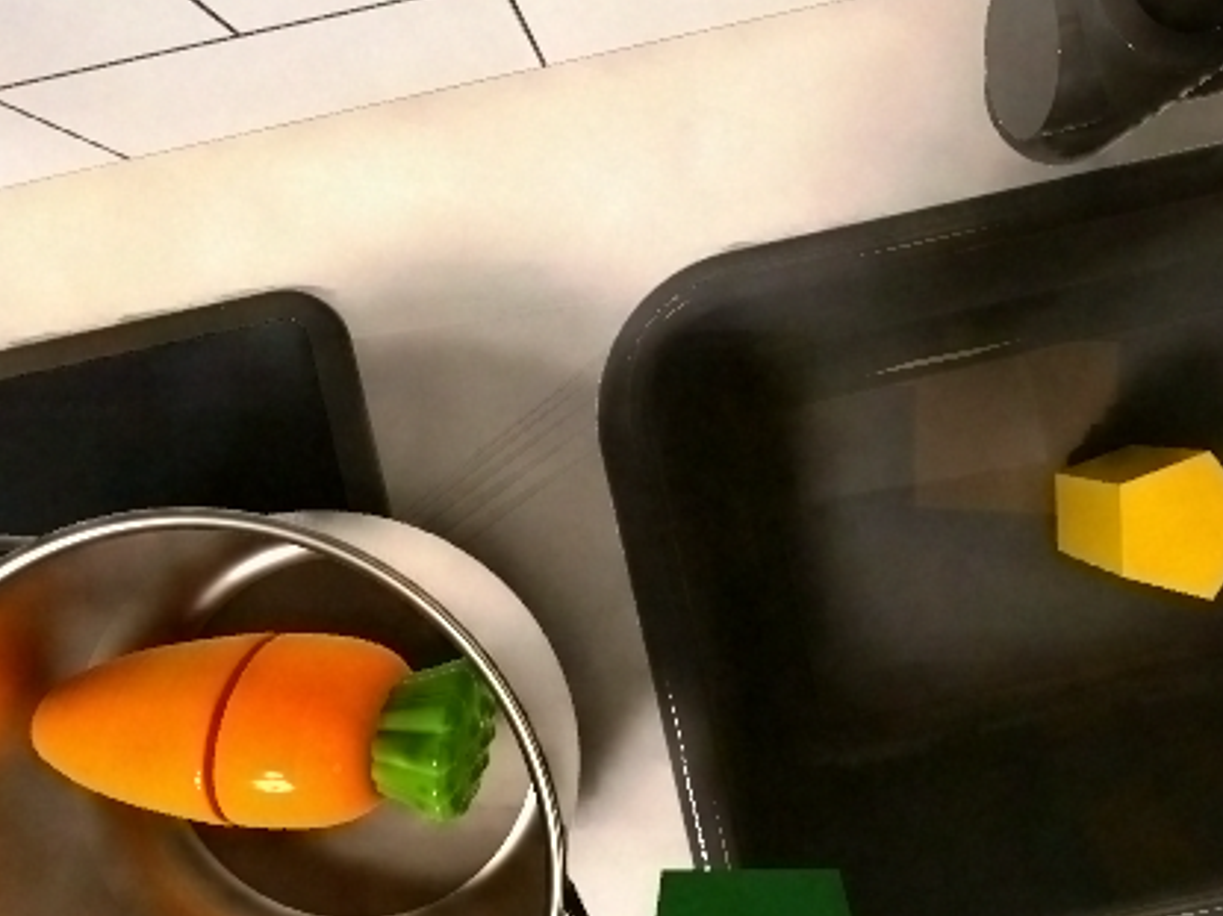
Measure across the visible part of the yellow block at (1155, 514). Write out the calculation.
True size ≈ 3.9 cm
Edges: (1139, 580), (1172, 448)
Size in pixels = √((1172 − 1139)² + (580 − 448)²) = 136 px
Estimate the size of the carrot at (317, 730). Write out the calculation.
True size ≈ 8.5 cm
Edges: (32, 730), (495, 730)
Size in pixels = 495 − 32 = 463 px
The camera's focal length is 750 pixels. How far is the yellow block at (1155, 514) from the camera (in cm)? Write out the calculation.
Depth = focal length × true size / size in pixels = 750 × 3.9 / 136 = 21.5 cm
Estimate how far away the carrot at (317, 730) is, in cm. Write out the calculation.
Depth = focal length × true size / size in pixels = 750 × 8.5 / 463 = 13.8 cm
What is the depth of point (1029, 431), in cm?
23.7
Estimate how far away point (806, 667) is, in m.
0.240
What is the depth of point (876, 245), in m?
0.169
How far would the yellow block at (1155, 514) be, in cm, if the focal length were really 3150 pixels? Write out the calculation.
Depth = focal length × true size / size in pixels = 3150 × 3.9 / 136 = 90.3 cm
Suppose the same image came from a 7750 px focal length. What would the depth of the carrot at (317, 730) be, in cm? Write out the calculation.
Depth = focal length × true size / size in pixels = 7750 × 8.5 / 463 = 142.3 cm
